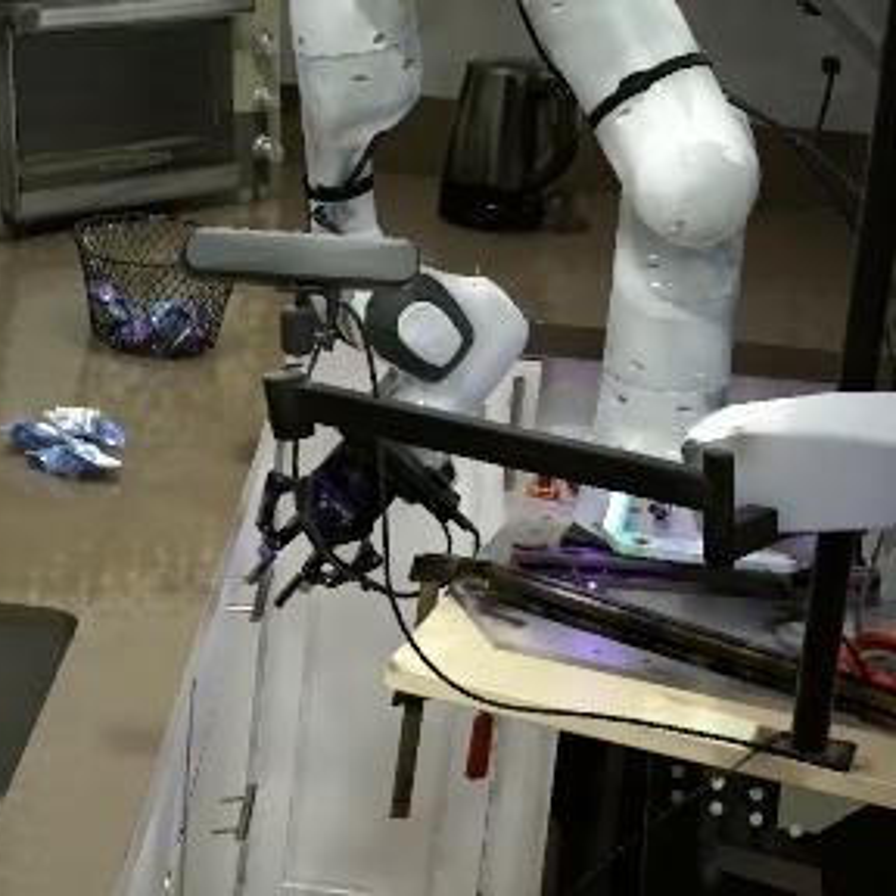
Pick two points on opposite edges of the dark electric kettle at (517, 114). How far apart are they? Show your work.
Real size: about 18.3 cm
Edge pixels: (501, 204), (529, 56)
Size in pixels = sqrt((529 - 501)^2 + (204 - 56)^2) = 151 px
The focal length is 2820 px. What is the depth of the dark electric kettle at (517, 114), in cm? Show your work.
Distance = focal length * real size / size in pixels = 2820 * 18.3 / 151 = 341.8 cm
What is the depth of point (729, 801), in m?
3.22
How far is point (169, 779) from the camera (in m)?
2.24
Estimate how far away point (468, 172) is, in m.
3.44
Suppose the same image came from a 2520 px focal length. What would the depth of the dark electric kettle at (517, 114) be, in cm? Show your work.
Distance = focal length * real size / size in pixels = 2520 * 18.3 / 151 = 305.4 cm
